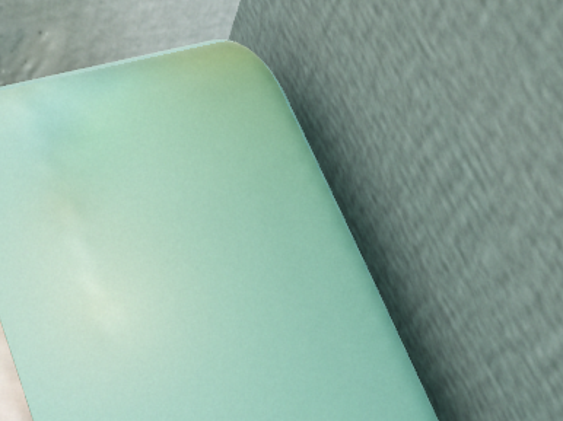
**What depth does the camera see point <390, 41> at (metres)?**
0.276 m

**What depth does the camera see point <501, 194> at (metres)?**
0.246 m

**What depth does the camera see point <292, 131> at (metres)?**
0.301 m

